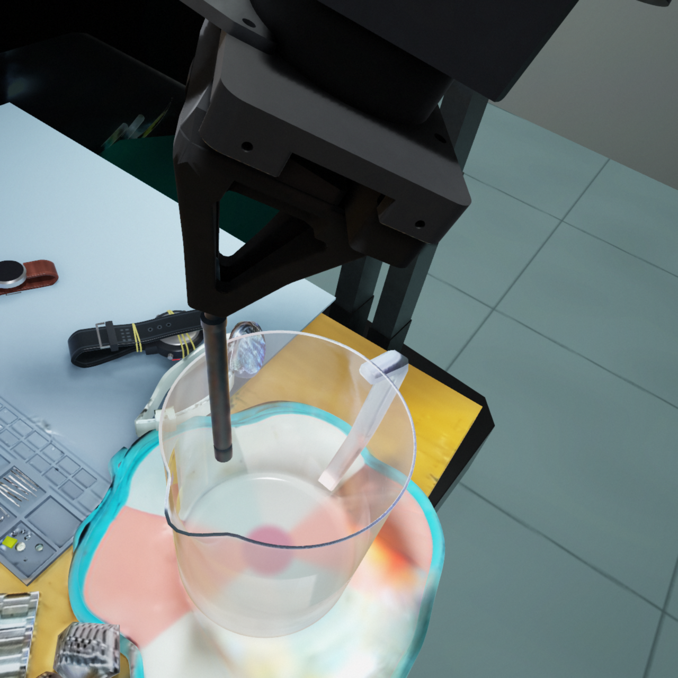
The clear plastic measuring jug at pixel (304, 411) and the silver watch bracelet at pixel (77, 656) are 17.8 cm apart.
Measured from the camera, the black strap watch at pixel (166, 329) sits behind the clear plastic measuring jug at pixel (304, 411) by 10.2 cm.
Looking at the silver watch bracelet at pixel (77, 656) and the brown strap watch at pixel (10, 276), what sits nearer the lens is the silver watch bracelet.
The point at (139, 640) appears at a camera distance of 35.8 cm.
A string stretched from the brown strap watch at pixel (10, 276) to the black strap watch at pixel (166, 329) would measure 13.5 cm.
The point at (119, 430) and the point at (139, 640) sit about 14.6 cm from each other.
The offset in depth of the point at (24, 117) relative to the point at (329, 141) is 54.6 cm.
The direct distance between the point at (67, 391) and the point at (171, 274) works out to 14.6 cm.
